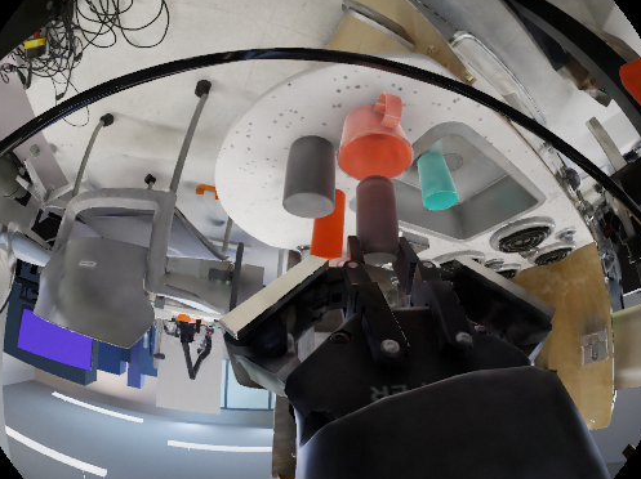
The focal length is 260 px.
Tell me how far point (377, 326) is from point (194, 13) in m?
0.823

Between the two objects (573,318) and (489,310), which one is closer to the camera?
(489,310)

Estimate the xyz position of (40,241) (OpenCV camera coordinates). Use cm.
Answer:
(-153.5, 1.1, 84.3)

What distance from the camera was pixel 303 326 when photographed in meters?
0.110

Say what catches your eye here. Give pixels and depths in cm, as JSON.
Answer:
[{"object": "teal green cup", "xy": [431, 177], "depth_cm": 30.0}, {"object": "gray chair", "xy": [134, 237], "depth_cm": 80.9}, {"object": "gray cylinder cup", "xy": [305, 165], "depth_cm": 20.5}, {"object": "orange-red mug", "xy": [391, 152], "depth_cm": 20.8}]

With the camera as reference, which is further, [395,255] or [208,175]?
[208,175]

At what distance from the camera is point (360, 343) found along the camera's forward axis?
78 millimetres

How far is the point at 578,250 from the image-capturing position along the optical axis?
42.7 cm

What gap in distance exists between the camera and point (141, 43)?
1.642 feet

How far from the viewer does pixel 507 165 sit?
0.226m

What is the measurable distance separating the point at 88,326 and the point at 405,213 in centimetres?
67.1

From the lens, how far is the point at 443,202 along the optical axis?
1.069 feet

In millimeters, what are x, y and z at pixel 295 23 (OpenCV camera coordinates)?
(-64, -571, 525)

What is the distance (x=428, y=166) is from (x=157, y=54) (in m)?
0.837

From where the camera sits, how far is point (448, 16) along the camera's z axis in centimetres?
45.2

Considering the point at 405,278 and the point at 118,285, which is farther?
the point at 118,285

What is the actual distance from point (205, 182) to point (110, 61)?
763 millimetres

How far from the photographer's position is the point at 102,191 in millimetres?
531
